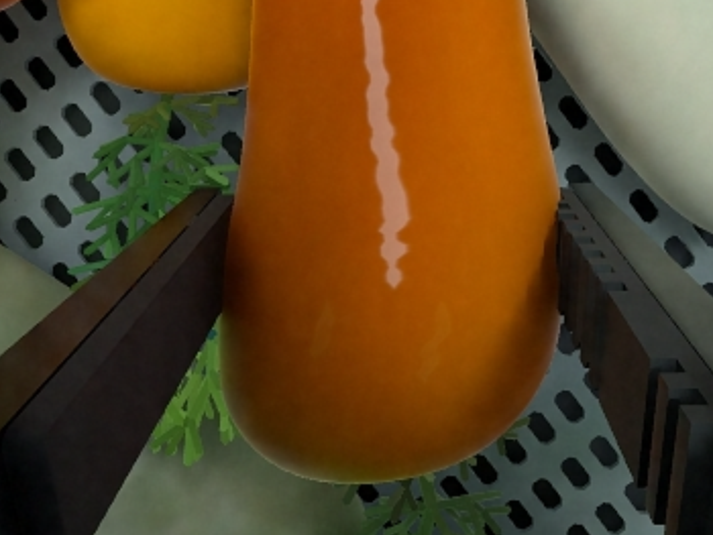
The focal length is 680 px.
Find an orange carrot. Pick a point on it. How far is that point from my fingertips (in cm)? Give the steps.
Where the fingertips would meet: at (394, 228), depth ~ 9.8 cm
Orange carrot: at (408, 13), depth ~ 7.5 cm
Forward = object depth - fingertip depth = 7.5 - 9.8 = -2.3 cm
Right of the fingertips ~ 0.2 cm
Down from the fingertips ~ -2.5 cm
Total distance = sqrt(forward**2 + right**2 + down**2) = sqrt((-2.3)**2 + 0.2**2 + (-2.5)**2) = 3.4 cm
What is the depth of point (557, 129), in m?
0.136
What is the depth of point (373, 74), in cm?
7.5
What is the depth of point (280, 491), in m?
0.110
